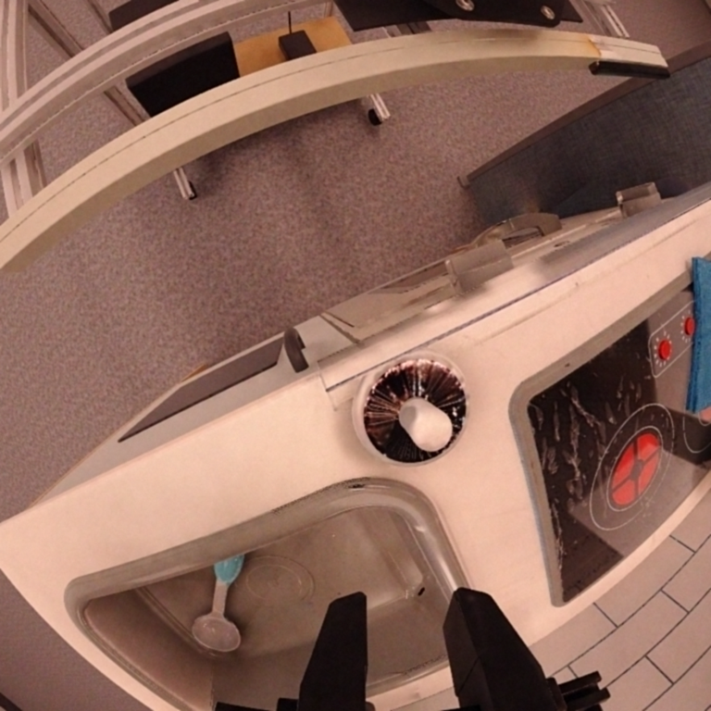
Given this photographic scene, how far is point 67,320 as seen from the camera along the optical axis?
67.5 centimetres

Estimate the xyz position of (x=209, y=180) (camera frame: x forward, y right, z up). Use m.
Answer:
(0.688, -0.318, 0.383)

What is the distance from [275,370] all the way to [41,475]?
0.998 metres

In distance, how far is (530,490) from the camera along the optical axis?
168 mm

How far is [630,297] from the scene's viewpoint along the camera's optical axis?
0.164 m

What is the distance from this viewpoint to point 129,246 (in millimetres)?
679

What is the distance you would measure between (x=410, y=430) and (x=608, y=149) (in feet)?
1.732

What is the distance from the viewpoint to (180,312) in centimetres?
72.4

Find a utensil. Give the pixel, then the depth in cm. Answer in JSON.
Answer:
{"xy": [208, 627], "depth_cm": 21.8}

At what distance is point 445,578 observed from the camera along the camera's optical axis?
0.542 ft

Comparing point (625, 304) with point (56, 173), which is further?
point (56, 173)

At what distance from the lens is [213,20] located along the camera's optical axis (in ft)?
0.380

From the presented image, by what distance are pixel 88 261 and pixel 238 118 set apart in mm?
799

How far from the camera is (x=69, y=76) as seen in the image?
10.1cm

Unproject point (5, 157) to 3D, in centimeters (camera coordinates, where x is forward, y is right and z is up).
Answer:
(10.8, -18.6, 10.5)

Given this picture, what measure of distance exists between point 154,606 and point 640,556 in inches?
15.95

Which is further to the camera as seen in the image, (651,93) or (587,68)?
(651,93)

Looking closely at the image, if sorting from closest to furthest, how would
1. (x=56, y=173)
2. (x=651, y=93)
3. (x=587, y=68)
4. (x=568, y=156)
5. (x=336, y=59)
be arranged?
(x=336, y=59), (x=587, y=68), (x=651, y=93), (x=568, y=156), (x=56, y=173)
